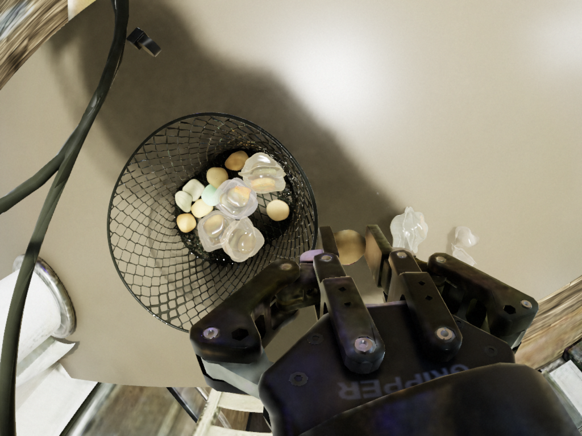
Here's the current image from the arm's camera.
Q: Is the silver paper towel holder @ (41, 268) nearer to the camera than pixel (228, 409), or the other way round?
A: The silver paper towel holder @ (41, 268).
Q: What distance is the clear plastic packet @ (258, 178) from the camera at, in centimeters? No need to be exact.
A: 27 centimeters.
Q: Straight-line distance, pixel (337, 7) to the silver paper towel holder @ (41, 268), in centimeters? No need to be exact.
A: 59 centimeters.
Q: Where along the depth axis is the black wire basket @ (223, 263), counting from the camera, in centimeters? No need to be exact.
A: 33 centimeters.
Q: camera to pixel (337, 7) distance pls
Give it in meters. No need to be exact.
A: 0.24 meters.
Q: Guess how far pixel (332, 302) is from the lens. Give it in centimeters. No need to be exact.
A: 9 centimeters.
